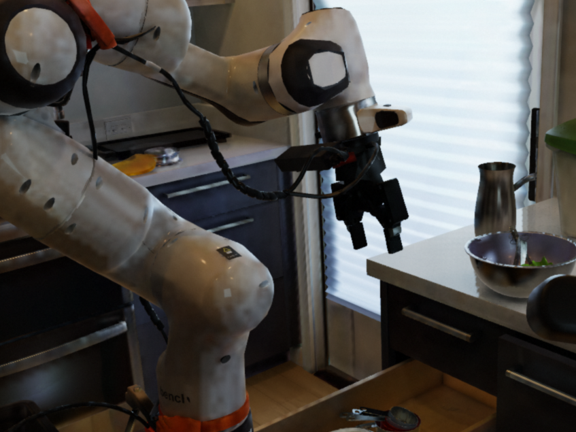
The vector from the tall silver pitcher at pixel (487, 207) to the point at (428, 358) has a length of 0.34 meters.
The camera is separated from the point at (392, 179) by 1.06 meters.
By my estimate, the tall silver pitcher at pixel (487, 207) is 1.61 meters from the camera.
The distance separating the measuring cup at pixel (399, 413) and the point at (177, 398) is roughly 0.70 meters.
Measured from the camera, the measuring cup at pixel (399, 413) is 1.51 meters away.
Weighing the point at (215, 174) against the point at (283, 420) for camera distance, the nearer is the point at (283, 420).
In this photo, of the point at (177, 398) and the point at (428, 358), the more distant one is the point at (428, 358).
The range from the camera to the point at (191, 342) is 0.87 meters.
